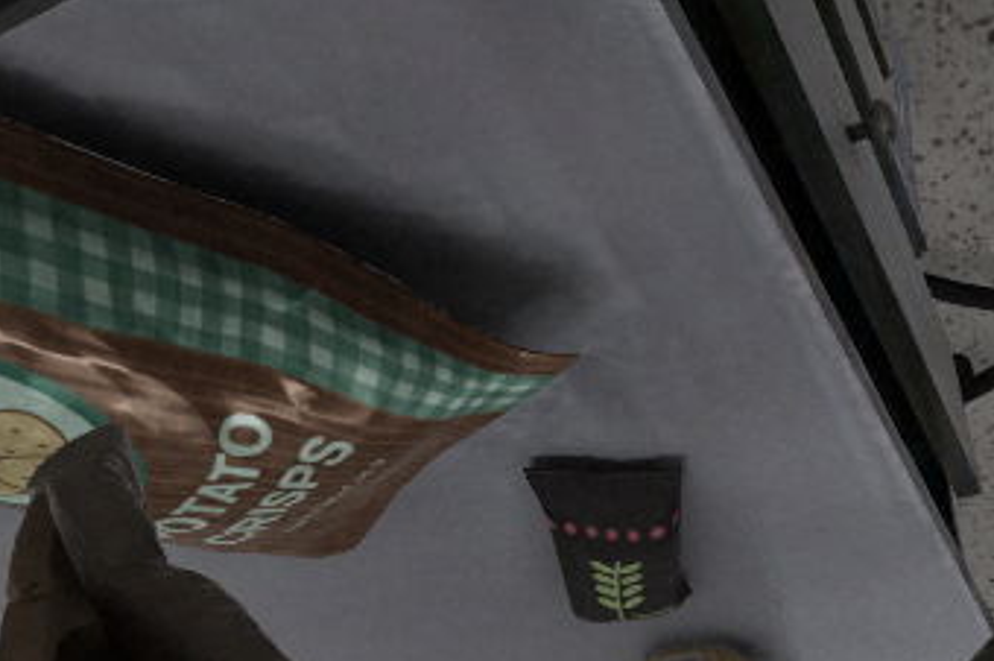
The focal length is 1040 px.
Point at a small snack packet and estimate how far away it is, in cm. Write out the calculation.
Pixel: (612, 551)
Opposite edges: (556, 546), (680, 535)
Size in pixels = sqrt((680 - 556)^2 + (546 - 535)^2) = 124 px
Real size ≈ 5.6 cm
Depth = focal length * real size / size in pixels = 1040 * 5.6 / 124 = 47.0 cm
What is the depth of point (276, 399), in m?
0.30
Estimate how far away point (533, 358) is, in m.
0.32
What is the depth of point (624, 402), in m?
0.40
